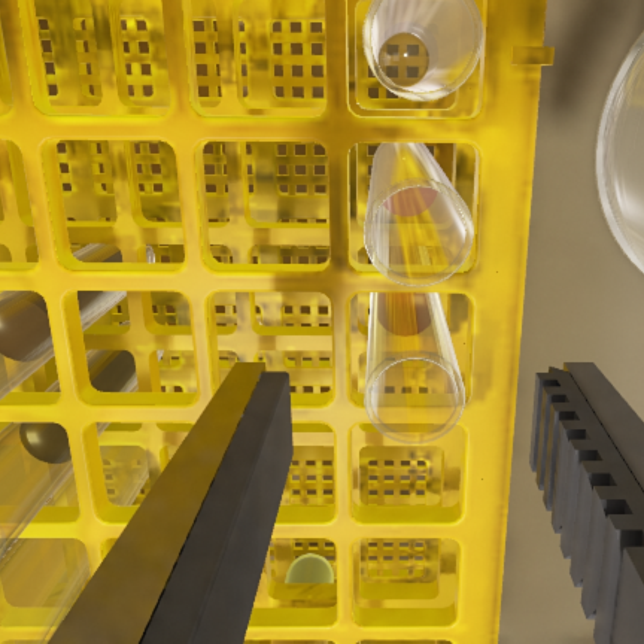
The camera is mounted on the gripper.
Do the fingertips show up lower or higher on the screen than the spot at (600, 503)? higher
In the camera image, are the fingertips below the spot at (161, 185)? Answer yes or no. yes
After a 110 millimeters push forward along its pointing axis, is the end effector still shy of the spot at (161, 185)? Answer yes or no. no
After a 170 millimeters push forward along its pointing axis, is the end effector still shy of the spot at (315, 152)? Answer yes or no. no
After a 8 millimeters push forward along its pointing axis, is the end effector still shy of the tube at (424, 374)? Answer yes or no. yes
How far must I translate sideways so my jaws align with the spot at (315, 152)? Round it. left 2 centimeters
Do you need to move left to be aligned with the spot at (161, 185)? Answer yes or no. yes
